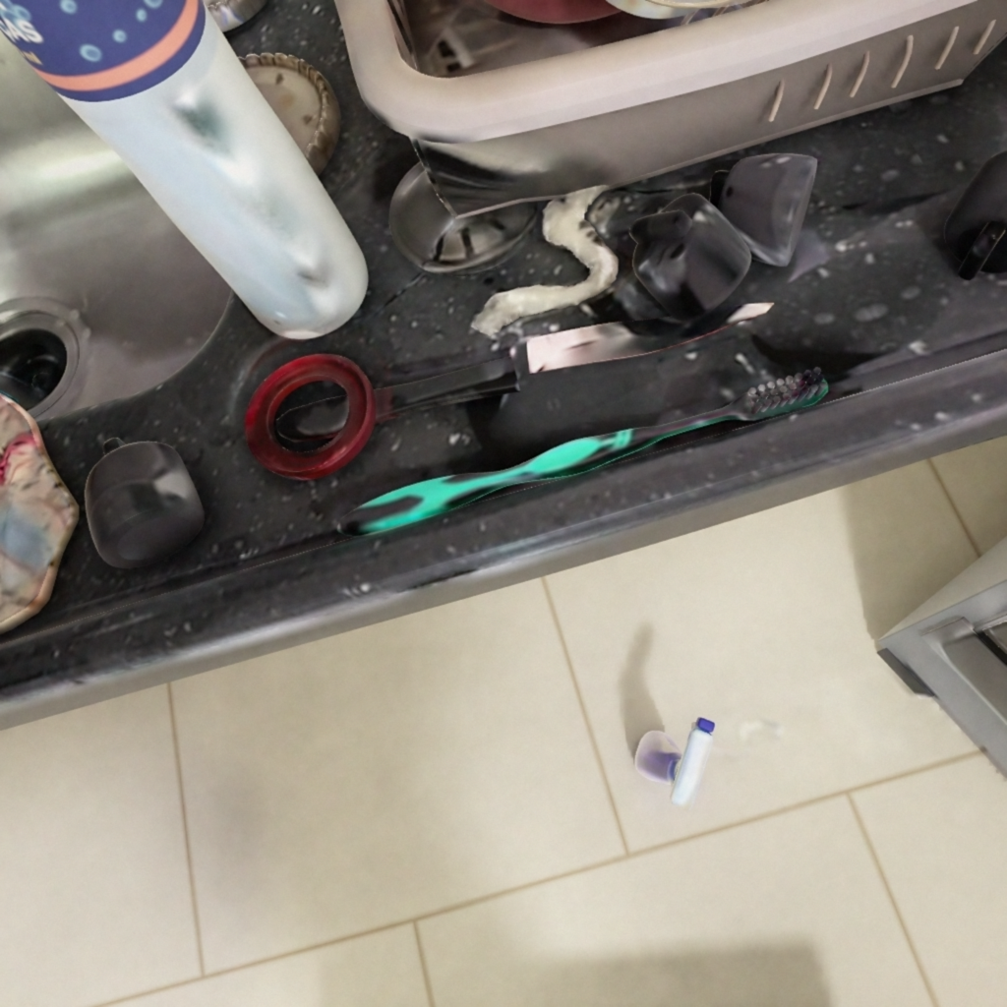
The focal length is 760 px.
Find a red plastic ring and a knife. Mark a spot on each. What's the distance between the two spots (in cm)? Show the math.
Red plastic ring: at (291, 462), depth ≈ 31.6 cm
Knife: at (583, 349), depth ≈ 32.0 cm
Offset in the image plane ≈ 13.1 cm
Depth offset = 32.0 - 31.6 = 0.4 cm
Distance = √(offset in the image plane² + depth offset²) = √(13.1² + 0.4²) = 13.1 cm
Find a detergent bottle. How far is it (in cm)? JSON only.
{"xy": [287, 246], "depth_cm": 29.0}
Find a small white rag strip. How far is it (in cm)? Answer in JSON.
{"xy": [500, 306], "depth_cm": 32.7}
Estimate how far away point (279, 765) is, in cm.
115.4
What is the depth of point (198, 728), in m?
1.19
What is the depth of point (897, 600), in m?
1.11
